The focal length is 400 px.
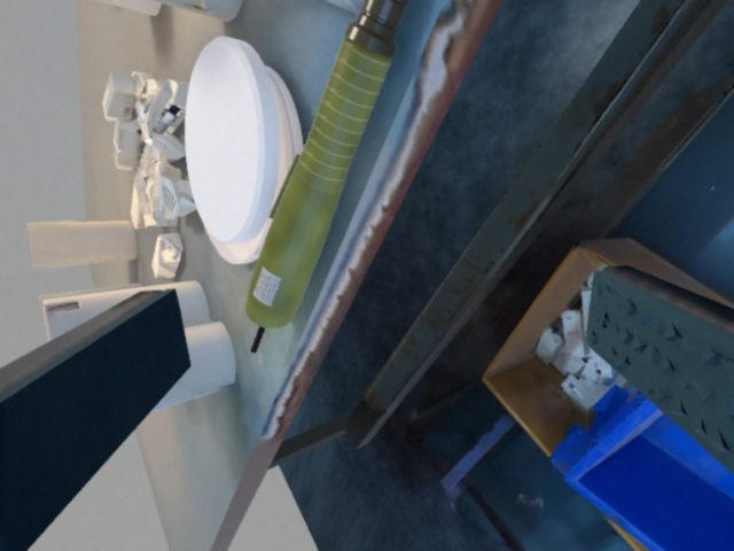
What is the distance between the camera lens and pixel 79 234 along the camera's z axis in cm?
78.6

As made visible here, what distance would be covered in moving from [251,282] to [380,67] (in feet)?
0.603

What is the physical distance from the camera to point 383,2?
210mm

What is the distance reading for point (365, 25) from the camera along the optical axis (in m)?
0.217

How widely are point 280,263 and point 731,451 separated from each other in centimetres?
26.7

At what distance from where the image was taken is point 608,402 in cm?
76.6

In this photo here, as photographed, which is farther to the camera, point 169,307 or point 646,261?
point 646,261

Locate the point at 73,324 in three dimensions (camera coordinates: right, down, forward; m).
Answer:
(-0.329, 0.055, 0.455)

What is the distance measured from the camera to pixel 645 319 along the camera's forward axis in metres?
0.073

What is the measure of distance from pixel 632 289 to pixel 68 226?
0.950 meters

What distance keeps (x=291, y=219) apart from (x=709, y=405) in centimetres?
24.7

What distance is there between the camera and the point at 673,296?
7.1cm

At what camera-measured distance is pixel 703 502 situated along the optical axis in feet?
2.309

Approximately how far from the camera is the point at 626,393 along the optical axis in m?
0.748

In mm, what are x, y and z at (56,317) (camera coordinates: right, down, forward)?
(-344, 46, 449)

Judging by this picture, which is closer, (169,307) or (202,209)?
(169,307)

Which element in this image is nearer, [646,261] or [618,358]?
[618,358]
